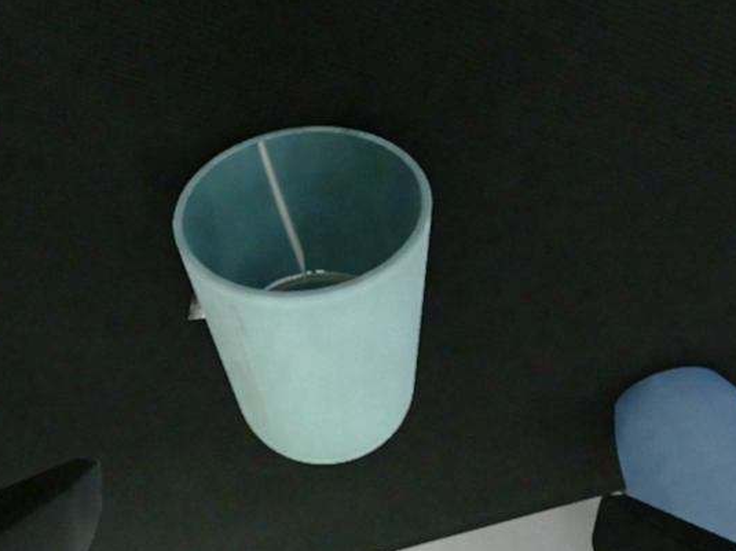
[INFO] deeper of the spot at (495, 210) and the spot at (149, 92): the spot at (495, 210)
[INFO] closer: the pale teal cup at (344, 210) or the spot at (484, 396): the pale teal cup at (344, 210)
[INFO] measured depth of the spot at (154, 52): 7.1 inches
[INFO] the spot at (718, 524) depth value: 10.4 inches
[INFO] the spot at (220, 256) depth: 8.2 inches
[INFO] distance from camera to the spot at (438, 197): 9.1 inches
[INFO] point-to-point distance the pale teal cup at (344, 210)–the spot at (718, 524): 7.7 inches
